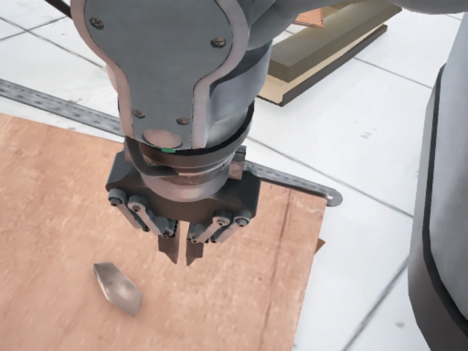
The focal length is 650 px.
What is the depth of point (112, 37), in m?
0.208
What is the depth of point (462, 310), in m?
0.437
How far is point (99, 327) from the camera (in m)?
0.505
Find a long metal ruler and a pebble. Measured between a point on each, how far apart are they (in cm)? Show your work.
Long metal ruler: pixel (91, 115), depth ≈ 75.0 cm
Pebble: pixel (111, 285), depth ≈ 52.2 cm
Gap across the image ≈ 17.2 cm
Depth gap = 75.0 − 52.2 = 22.8 cm
Total distance = √(gap across the image² + depth gap²) = √(17.2² + 22.8²) = 28.6 cm
